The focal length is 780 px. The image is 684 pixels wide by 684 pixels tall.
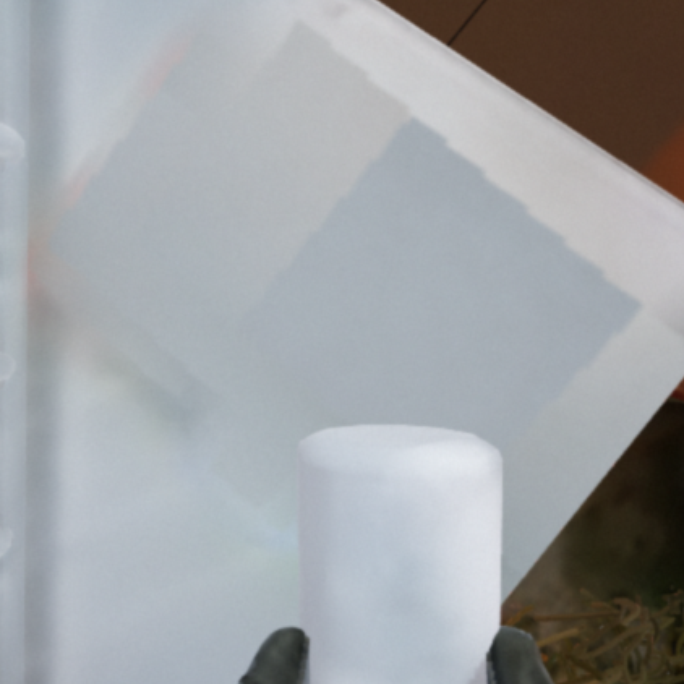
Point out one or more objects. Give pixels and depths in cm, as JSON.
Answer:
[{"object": "small white cylinder", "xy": [422, 547], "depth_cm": 8.2}]

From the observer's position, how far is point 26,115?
0.177 meters

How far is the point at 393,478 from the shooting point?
0.263ft

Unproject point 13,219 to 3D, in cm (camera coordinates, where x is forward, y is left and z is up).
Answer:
(18.1, 7.5, 3.0)

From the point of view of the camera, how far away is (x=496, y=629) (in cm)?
9.0

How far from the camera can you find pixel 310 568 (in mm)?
89

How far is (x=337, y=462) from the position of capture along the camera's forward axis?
82mm

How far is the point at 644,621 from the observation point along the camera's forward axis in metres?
0.391

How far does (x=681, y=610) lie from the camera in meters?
0.430

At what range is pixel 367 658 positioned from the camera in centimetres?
8.8
